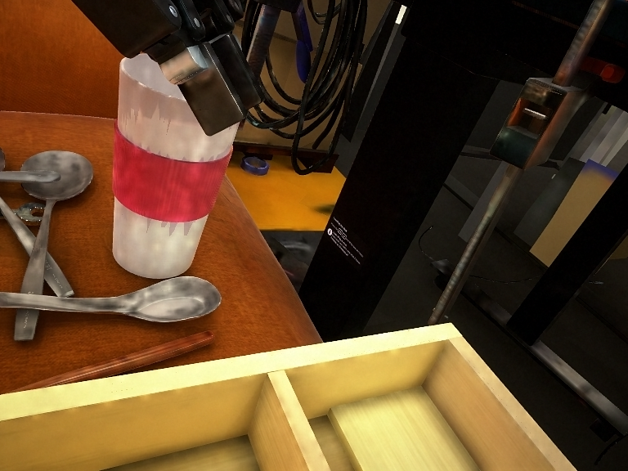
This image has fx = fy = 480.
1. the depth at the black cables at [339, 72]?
approximately 43.6 centimetres
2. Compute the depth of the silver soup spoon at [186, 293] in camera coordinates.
approximately 38.7 centimetres
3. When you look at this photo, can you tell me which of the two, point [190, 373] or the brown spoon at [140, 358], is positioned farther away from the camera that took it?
the brown spoon at [140, 358]
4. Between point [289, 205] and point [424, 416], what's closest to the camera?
point [424, 416]
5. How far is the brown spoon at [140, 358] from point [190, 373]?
approximately 19.2 centimetres
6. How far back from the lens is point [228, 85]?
approximately 22.0 centimetres
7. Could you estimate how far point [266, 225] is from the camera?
approximately 137.7 centimetres
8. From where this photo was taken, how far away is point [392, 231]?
approximately 46.6 centimetres
